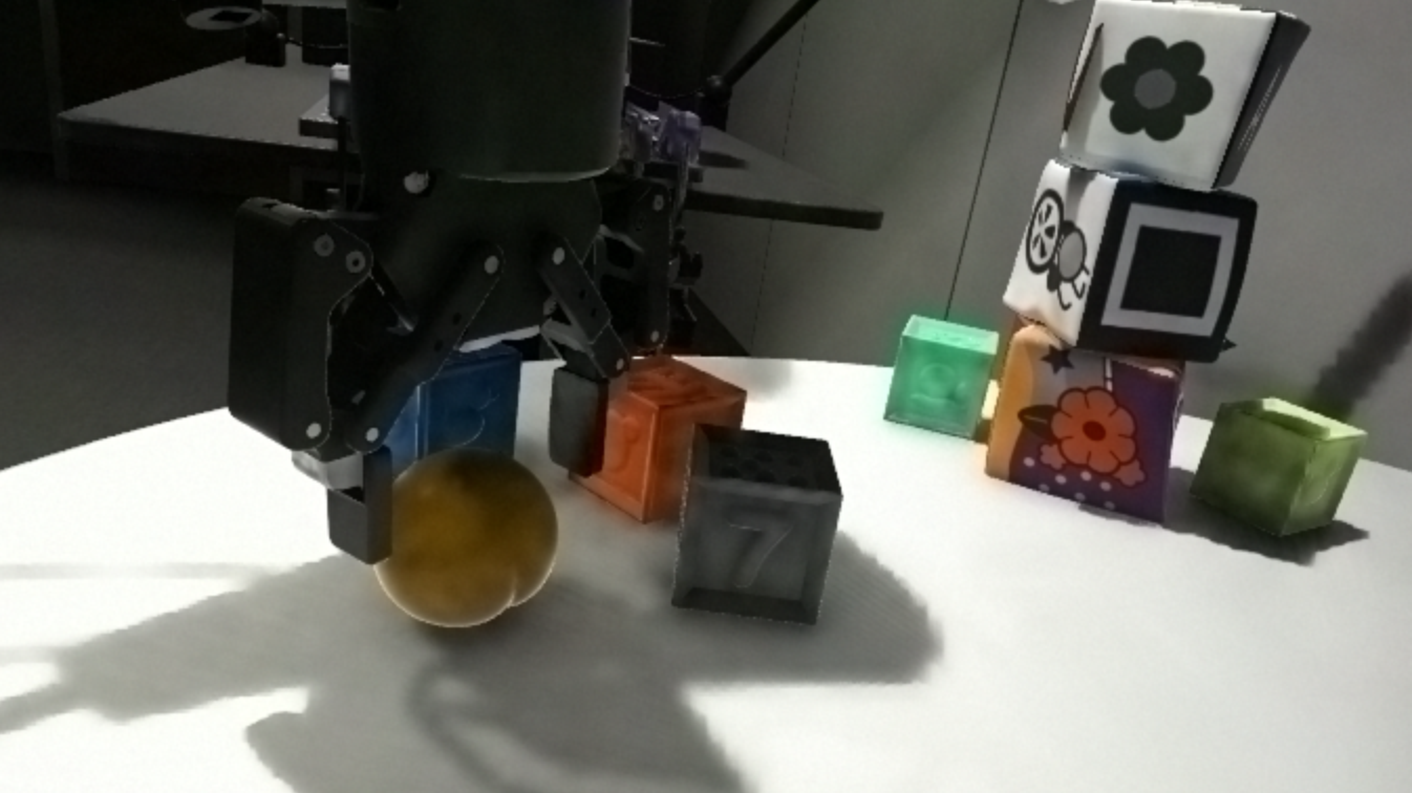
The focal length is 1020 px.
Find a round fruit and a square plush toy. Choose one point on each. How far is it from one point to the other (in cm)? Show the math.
Round fruit: pixel (475, 569), depth ~ 31.4 cm
Square plush toy: pixel (1134, 271), depth ~ 48.1 cm
Offset in the image plane ~ 29.9 cm
Depth offset = 48.1 - 31.4 = 16.7 cm
Straight-line distance = sqrt(offset in the image plane**2 + depth offset**2) = sqrt(29.9**2 + 16.7**2) = 34.2 cm
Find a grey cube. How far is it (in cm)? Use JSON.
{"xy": [724, 544], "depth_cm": 36.6}
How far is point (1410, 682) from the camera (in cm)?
40.0
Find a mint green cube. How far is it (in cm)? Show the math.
Position in the image: (930, 395)
Edge pixels: (894, 365), (987, 387)
Size in the image = sqrt((987 - 894)**2 + (387 - 365)**2) = 96 px
Actual size ~ 5.4 cm
Depth = focal length * actual size / size in the image = 1020 * 5.4 / 96 = 57.4 cm
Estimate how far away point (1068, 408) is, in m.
0.511
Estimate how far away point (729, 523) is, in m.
0.361
